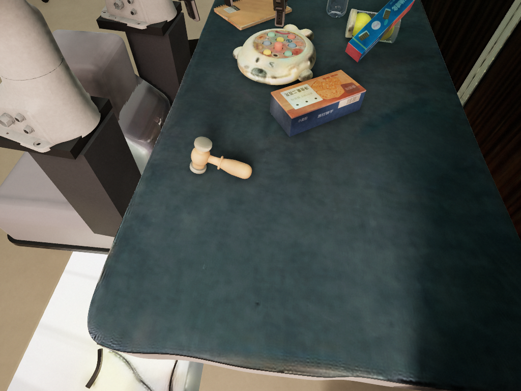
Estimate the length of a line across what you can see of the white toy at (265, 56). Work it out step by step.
True size ≈ 20.7 cm
Endpoints: (237, 61), (315, 50)
Size in the image = √((315 - 237)² + (61 - 50)²) = 79 px
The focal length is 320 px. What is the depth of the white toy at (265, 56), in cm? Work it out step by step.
Distance = focal length · true size / size in the image = 320 · 20.7 / 79 = 83.8 cm
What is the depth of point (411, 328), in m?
0.484
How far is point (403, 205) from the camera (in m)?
0.615
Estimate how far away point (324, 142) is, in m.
0.709
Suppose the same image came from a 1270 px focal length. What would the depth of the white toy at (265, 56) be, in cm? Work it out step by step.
Distance = focal length · true size / size in the image = 1270 · 20.7 / 79 = 332.8 cm
